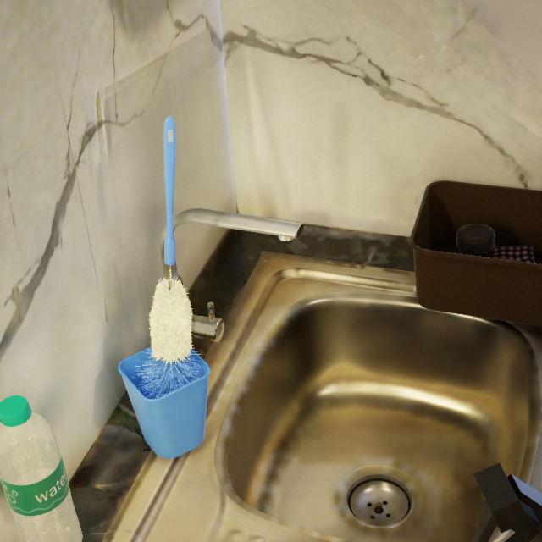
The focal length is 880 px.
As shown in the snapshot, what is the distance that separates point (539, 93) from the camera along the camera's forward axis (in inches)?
45.81

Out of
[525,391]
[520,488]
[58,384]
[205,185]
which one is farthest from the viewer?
[205,185]

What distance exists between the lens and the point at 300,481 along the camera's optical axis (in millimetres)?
1205

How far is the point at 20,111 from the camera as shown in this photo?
793 millimetres

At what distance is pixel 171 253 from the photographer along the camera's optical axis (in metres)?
0.894

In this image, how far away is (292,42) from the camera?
48.25 inches

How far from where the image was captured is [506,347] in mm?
1185

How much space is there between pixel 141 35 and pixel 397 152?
0.437m

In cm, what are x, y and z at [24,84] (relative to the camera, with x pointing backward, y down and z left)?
(-79.2, -16.8, 22.1)

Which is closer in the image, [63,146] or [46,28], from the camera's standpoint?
[46,28]

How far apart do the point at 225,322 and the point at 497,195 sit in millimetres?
428

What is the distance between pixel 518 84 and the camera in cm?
116.4

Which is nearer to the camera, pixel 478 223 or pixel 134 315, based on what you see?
pixel 134 315

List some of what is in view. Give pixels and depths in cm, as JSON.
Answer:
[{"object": "cleaning brush", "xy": [174, 340], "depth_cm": 92.4}, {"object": "steel tap handle", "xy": [208, 325], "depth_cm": 108.5}, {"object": "steel sink tap spout", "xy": [246, 223], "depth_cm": 96.8}]

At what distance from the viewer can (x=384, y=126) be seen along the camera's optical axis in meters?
1.257

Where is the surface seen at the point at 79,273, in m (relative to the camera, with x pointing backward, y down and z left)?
(-0.940, 0.002, 0.204)

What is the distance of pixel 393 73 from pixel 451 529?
61.0 cm

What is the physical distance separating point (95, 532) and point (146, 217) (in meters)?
0.377
